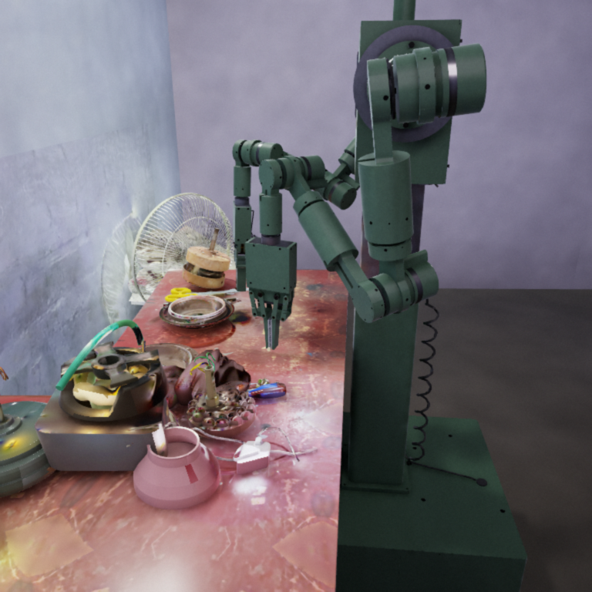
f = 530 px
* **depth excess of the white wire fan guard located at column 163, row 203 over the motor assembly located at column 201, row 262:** 1.0 ft
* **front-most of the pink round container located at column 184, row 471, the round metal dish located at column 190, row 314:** the pink round container
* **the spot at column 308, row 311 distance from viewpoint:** 4.8 ft
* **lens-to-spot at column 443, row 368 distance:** 8.6 ft
